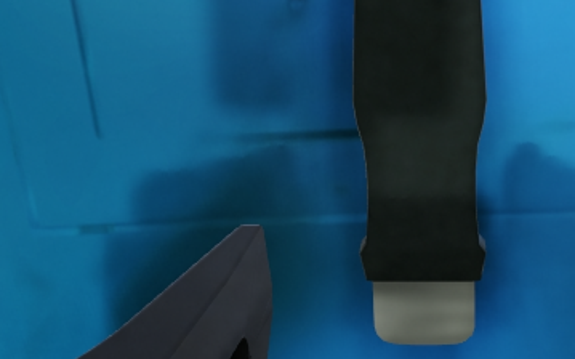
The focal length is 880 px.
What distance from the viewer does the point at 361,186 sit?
0.610ft

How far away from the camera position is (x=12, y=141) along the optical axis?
0.195m

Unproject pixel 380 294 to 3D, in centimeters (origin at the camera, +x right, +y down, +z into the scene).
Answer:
(2.0, 2.4, 18.7)

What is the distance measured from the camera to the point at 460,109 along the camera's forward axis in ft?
0.537

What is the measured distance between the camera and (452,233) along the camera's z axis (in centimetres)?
17.5

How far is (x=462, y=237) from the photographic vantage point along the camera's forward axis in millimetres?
175

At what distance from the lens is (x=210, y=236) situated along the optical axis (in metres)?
0.196

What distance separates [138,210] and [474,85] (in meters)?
0.079

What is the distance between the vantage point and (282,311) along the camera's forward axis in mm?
201

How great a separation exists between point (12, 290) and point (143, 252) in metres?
0.033

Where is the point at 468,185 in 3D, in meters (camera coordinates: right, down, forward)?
(0.036, 0.001, 0.171)

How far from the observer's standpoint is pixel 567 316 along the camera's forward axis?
19.0 centimetres

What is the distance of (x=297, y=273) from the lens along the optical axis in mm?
197

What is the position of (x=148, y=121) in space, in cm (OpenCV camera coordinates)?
(-2.9, -1.2, 18.8)
